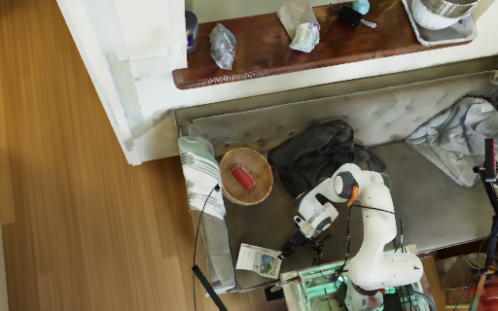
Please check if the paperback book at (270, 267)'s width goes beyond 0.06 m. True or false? true
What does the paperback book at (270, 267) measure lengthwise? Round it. roughly 0.2 m
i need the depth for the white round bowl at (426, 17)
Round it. roughly 2.1 m
